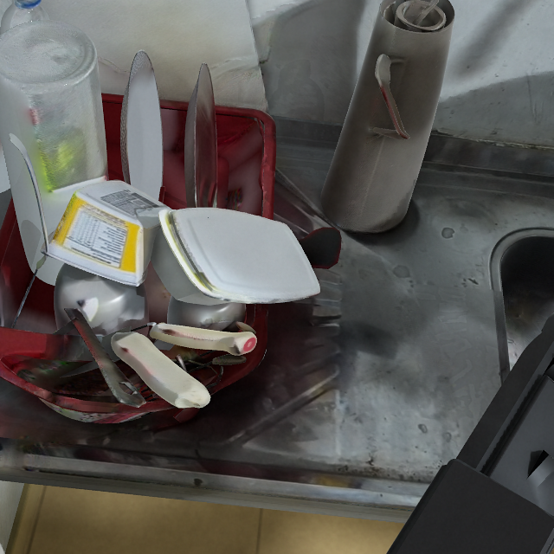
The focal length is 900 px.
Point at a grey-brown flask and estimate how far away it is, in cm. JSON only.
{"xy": [358, 182], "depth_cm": 103.9}
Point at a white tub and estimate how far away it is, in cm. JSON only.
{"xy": [219, 267], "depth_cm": 83.1}
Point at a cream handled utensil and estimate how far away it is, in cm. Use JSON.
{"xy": [245, 340], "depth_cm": 81.8}
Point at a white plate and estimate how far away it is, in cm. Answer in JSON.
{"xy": [138, 171], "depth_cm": 103.9}
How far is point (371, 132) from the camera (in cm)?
98.4
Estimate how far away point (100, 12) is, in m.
1.039
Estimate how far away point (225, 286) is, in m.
0.819
